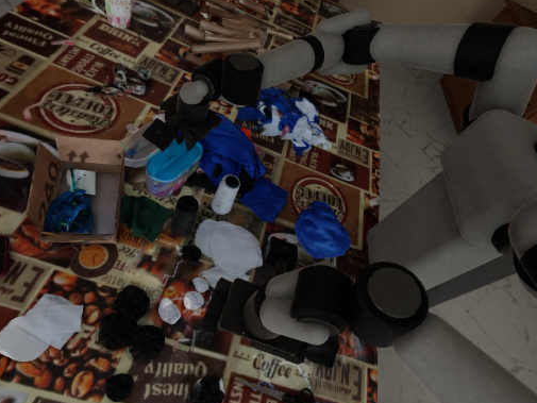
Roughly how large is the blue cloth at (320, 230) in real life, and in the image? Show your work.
Physical size: about 13.4 cm
Opposite edges: (320, 206), (320, 258)
Size in pixels = 258 - 206 = 52 px
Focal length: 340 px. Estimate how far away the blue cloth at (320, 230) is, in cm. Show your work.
Distance = focal length * physical size / size in pixels = 340 * 13.4 / 52 = 87.6 cm
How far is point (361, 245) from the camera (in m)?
0.856
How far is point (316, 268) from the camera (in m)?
0.335
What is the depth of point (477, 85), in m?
0.570
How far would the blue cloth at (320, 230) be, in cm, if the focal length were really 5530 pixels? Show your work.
Distance = focal length * physical size / size in pixels = 5530 * 13.4 / 52 = 1425.0 cm
